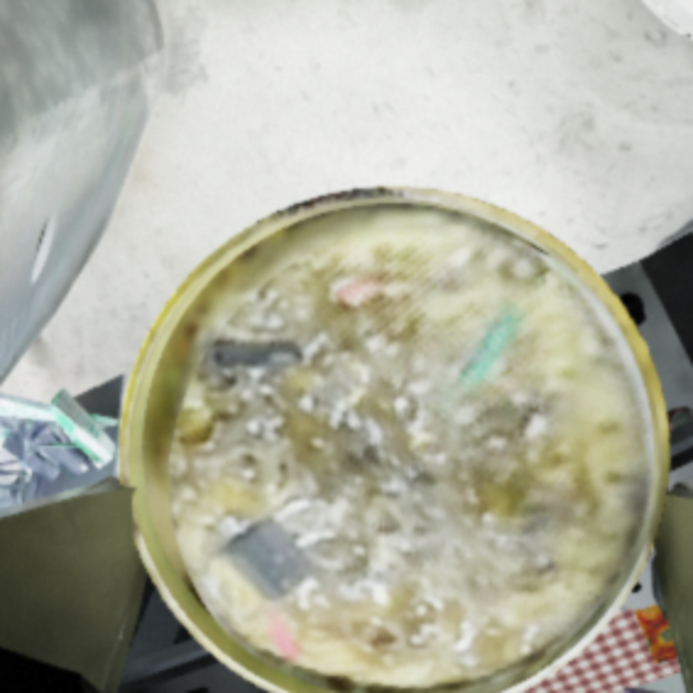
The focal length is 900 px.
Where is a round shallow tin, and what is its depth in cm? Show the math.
Position in the image: (324, 454)
Edge pixels: (203, 262), (587, 646)
Span in pixels = √((587 - 203)² + (646 - 262)²) = 543 px
Actual span ≈ 8.2 cm
Depth = focal length · actual span / span in pixels = 900 · 8.2 / 543 = 13.6 cm
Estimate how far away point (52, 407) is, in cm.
23.7
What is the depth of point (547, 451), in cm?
12.7
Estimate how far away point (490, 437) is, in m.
0.127
